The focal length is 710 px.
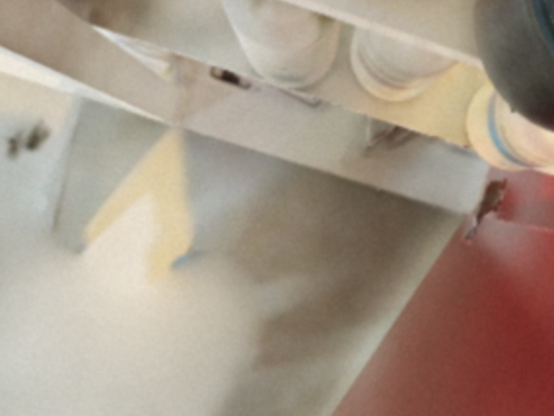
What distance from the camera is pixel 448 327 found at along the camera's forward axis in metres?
0.78

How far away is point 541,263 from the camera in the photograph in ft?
2.06

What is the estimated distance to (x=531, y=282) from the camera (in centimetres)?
62.1

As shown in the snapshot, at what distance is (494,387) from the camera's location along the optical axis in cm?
55.1

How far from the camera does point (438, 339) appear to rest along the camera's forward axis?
31.11 inches
